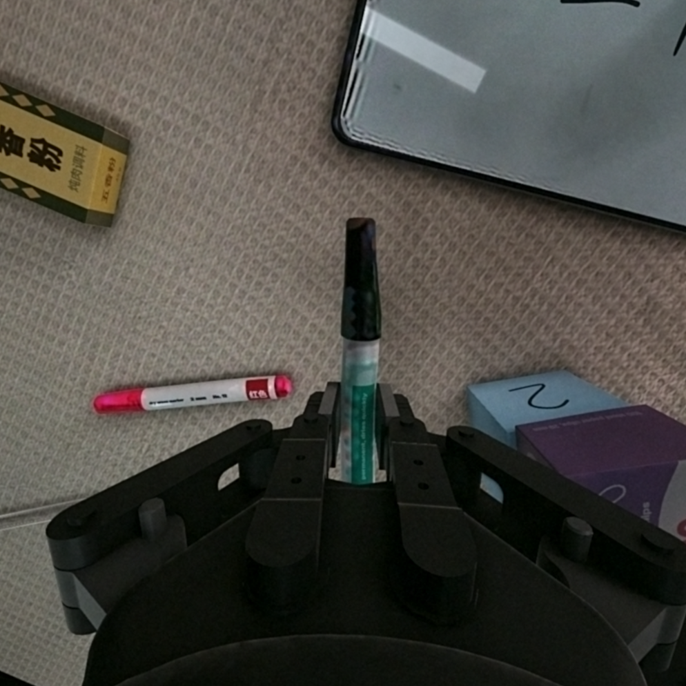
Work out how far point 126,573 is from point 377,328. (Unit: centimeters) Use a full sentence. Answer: The direct distance between point 126,573 and point 377,328 works out to 11 centimeters.
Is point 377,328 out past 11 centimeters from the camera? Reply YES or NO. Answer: YES
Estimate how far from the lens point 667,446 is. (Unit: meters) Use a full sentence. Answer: From the viewpoint of this photo, point 667,446 is 0.14 meters away.
